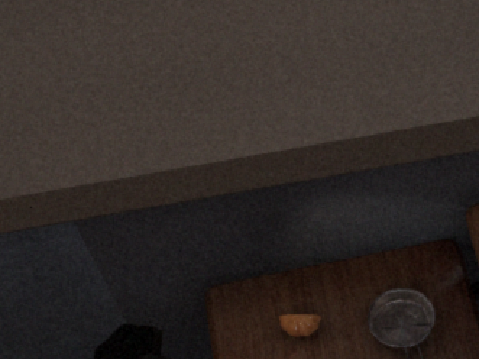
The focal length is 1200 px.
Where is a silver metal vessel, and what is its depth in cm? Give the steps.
Location: (405, 314)
Opposite edges: (390, 351), (434, 309)
Span in the image = sqrt((434 - 390)^2 + (351 - 309)^2) = 61 px
Physical span ≈ 8.9 cm
Depth = focal length * physical span / span in the image = 1200 * 8.9 / 61 = 175.1 cm
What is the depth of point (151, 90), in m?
2.843
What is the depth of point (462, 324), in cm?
179.0
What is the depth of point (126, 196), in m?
1.670
